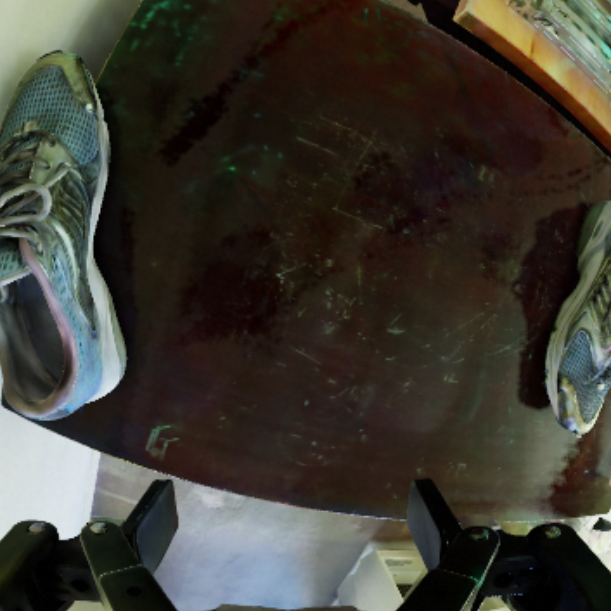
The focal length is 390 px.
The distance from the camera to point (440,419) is 14.2 inches.
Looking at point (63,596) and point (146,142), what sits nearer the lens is point (63,596).
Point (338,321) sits 12.7 inches from the camera.
